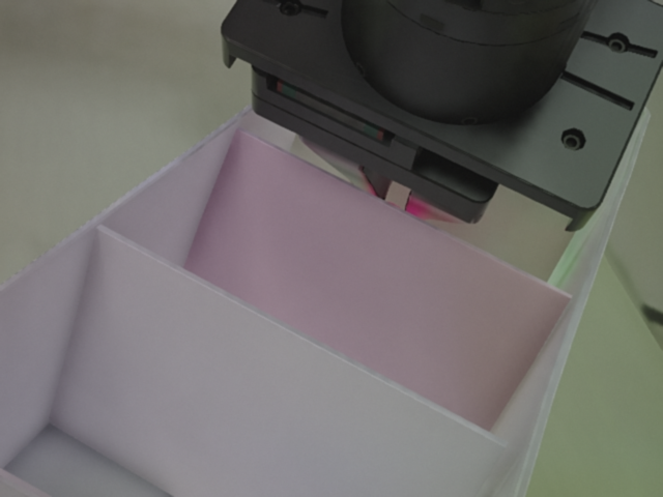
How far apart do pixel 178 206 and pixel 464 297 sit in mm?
85

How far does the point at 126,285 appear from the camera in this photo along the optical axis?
24.1 cm

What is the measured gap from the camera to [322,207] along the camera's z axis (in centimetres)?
29.7

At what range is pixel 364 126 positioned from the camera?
251 mm

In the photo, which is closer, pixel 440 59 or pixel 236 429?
pixel 440 59

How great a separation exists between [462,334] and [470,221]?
0.141 feet

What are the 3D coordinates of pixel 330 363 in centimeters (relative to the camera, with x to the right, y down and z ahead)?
(0.0, 2.6, 22.8)

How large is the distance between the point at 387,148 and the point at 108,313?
7.9cm

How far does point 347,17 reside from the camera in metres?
0.239

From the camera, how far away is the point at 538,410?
22.9cm

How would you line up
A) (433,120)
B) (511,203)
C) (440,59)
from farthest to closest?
(511,203) > (433,120) > (440,59)

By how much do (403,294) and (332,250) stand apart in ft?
0.081

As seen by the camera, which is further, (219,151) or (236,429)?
(219,151)

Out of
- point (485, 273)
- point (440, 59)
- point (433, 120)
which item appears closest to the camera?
point (440, 59)

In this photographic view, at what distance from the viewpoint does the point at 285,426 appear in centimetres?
24.2

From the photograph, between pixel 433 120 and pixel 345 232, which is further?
pixel 345 232

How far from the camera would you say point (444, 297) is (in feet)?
0.964

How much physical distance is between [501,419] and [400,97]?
0.332ft

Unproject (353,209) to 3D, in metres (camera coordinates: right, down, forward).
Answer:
(0.006, -0.011, 0.294)

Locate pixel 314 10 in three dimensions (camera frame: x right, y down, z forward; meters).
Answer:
(-0.004, -0.059, 0.253)

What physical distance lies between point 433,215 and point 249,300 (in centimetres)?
6.6

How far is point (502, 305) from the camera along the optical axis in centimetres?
28.8

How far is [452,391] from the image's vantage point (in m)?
0.306
